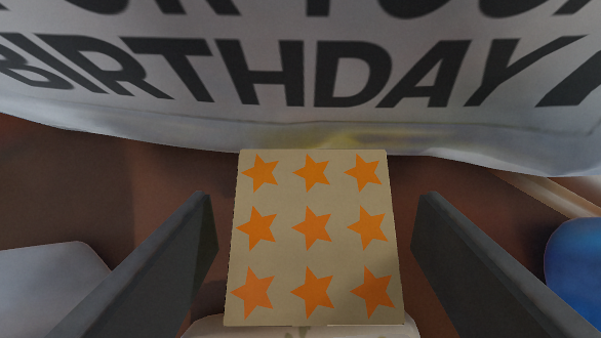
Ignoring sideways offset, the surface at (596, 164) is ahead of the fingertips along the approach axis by 7 mm.
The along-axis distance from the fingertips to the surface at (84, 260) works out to 5 mm.
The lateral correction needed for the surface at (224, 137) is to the left.
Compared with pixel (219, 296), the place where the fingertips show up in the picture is higher.
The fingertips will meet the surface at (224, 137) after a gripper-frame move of 41 mm left, 32 mm up and 17 mm forward.
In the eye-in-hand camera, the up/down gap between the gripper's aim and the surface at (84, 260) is 27 mm down.
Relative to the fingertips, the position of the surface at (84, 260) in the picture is lower.
